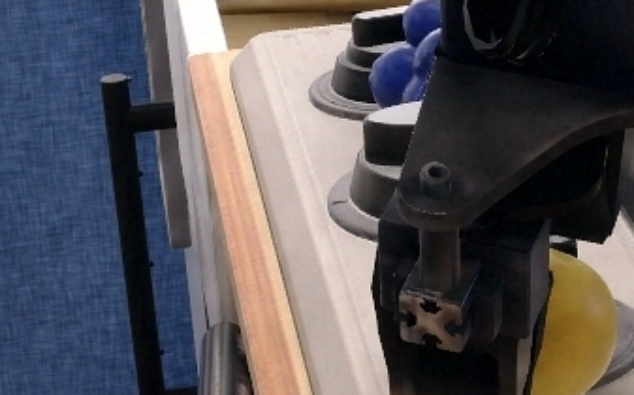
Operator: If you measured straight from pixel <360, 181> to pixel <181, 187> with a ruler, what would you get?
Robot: 653 millimetres
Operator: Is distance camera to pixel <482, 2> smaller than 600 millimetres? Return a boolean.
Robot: true
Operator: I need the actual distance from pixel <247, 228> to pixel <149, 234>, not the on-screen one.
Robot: 962 millimetres
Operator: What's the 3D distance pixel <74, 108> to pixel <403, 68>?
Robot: 931 millimetres
